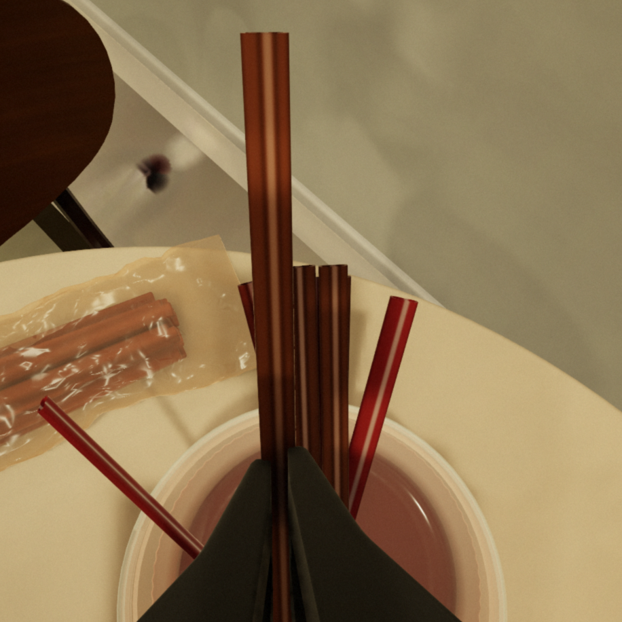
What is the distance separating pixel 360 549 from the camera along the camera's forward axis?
7.2 cm

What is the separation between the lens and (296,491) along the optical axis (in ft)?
0.29

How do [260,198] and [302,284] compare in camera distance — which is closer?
[260,198]

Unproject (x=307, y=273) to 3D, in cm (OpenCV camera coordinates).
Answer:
(-0.1, -0.8, 12.9)

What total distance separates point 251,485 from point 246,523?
0.01 metres

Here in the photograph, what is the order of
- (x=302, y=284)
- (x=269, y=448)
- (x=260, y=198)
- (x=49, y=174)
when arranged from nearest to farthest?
(x=260, y=198)
(x=269, y=448)
(x=302, y=284)
(x=49, y=174)

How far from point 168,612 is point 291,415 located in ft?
0.14

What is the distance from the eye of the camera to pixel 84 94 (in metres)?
0.45

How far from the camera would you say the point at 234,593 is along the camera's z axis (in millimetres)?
68

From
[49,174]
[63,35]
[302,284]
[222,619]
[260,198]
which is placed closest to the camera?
[222,619]

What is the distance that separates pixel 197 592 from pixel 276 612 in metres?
0.07

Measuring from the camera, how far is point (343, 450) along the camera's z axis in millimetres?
141

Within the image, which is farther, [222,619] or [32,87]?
[32,87]

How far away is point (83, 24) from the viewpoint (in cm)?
40.5

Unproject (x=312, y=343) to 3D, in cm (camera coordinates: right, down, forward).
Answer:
(0.0, 0.7, 13.3)

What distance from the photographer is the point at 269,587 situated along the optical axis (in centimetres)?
9.9

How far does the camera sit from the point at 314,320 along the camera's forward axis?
0.13 m

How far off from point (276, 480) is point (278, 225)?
0.05m

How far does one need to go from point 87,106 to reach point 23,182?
8.9 cm

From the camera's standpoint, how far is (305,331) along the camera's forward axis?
0.434ft

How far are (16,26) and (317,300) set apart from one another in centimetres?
37.2

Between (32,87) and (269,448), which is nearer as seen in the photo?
(269,448)

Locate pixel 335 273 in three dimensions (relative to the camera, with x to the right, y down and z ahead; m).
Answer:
(0.005, -0.008, 0.129)
